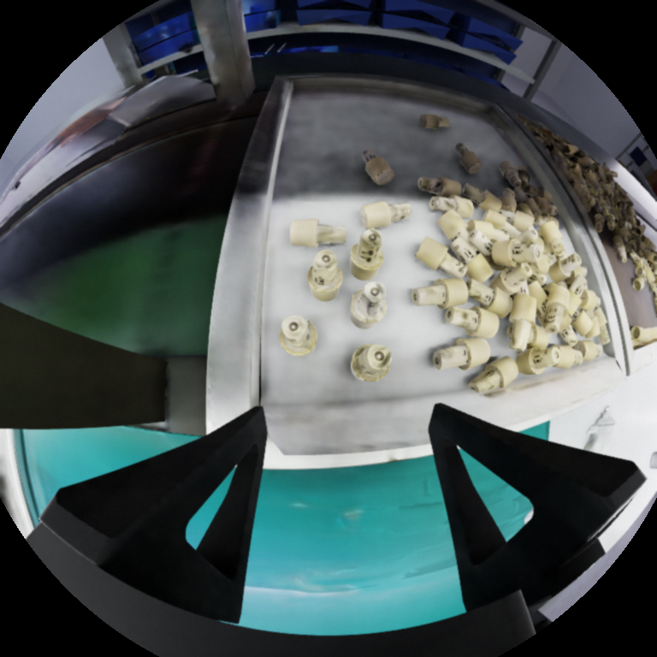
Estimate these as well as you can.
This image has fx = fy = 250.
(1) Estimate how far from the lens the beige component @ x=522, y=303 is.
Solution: approximately 144mm
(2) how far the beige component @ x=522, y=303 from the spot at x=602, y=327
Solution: approximately 158mm
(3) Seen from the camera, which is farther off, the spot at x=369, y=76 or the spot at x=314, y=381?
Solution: the spot at x=369, y=76
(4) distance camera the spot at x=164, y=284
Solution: approximately 201mm
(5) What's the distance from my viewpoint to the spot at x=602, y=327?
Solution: approximately 159mm
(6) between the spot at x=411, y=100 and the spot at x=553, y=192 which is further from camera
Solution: the spot at x=411, y=100
